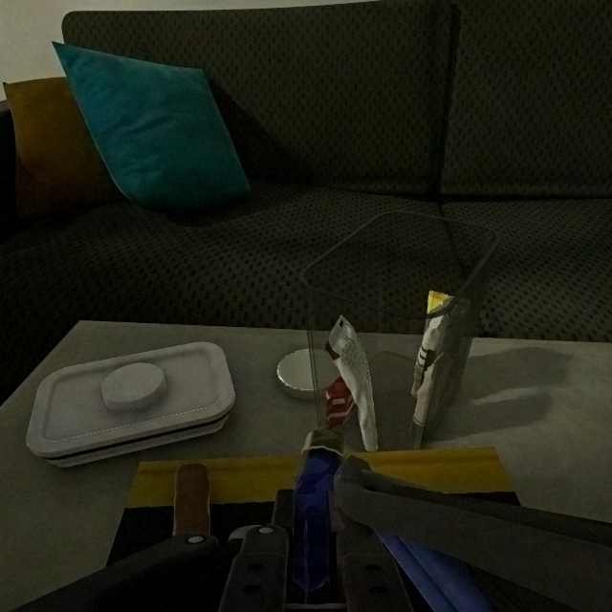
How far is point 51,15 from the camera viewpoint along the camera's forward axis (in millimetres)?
1202

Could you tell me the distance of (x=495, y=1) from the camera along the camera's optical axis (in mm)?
928

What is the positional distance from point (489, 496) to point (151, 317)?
498mm

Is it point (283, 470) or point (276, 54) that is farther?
point (276, 54)

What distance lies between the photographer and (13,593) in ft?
0.998

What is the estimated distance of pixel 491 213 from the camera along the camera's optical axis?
3.314 ft

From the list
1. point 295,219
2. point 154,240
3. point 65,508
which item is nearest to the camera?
point 65,508

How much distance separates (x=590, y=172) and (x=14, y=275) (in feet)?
3.518

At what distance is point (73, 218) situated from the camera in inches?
34.75

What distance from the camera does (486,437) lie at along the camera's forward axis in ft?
1.321

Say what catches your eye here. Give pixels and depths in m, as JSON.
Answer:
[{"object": "brown wrapper", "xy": [197, 476], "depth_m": 0.284}, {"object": "white lid", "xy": [180, 401], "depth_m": 0.407}, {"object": "clear container", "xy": [359, 390], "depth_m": 0.348}, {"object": "teal cushion", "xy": [145, 116], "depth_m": 0.798}]

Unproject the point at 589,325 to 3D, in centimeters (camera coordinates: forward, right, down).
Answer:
(64.9, 37.8, 2.6)

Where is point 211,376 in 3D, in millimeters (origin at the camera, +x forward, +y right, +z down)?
(434, -84, 63)

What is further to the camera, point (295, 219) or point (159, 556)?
point (295, 219)

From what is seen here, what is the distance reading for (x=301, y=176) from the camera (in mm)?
1048

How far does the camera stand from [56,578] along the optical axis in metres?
0.312

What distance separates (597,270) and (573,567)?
2.904 feet

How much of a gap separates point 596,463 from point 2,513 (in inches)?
17.57
